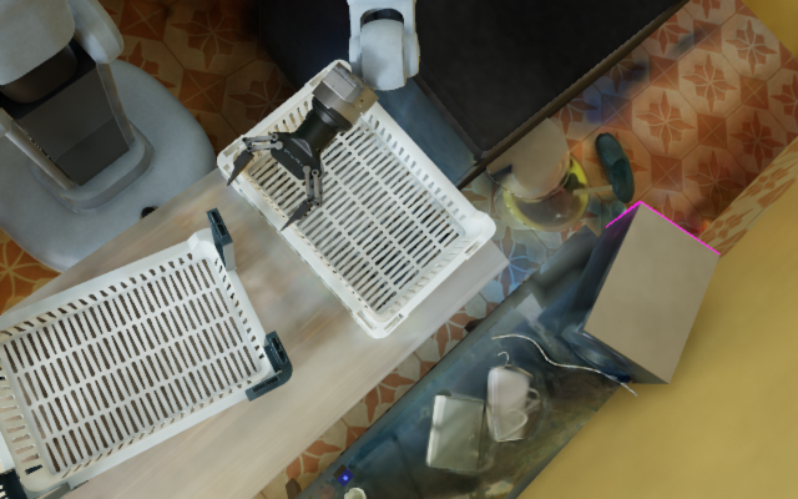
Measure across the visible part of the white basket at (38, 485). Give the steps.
True span ≈ 28.9 cm
Edge pixels: (83, 282), (153, 445)
Span in pixels = √((153 − 83)² + (445 − 282)²) = 177 px
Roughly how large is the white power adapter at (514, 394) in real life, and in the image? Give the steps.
True span ≈ 18.0 cm
Edge pixels: (514, 365), (514, 440)
Span in pixels = 440 − 365 = 75 px
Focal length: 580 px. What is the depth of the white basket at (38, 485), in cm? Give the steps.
Depth = focal length × true span / span in pixels = 580 × 28.9 / 177 = 94.7 cm
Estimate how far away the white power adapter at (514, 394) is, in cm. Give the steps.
Depth = focal length × true span / span in pixels = 580 × 18.0 / 75 = 139.2 cm
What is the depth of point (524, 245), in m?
2.038
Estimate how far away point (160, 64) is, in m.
1.873
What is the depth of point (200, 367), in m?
1.014
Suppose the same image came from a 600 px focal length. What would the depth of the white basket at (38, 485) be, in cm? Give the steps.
Depth = focal length × true span / span in pixels = 600 × 28.9 / 177 = 98.0 cm
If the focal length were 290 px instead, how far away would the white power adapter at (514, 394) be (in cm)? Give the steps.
Depth = focal length × true span / span in pixels = 290 × 18.0 / 75 = 69.6 cm
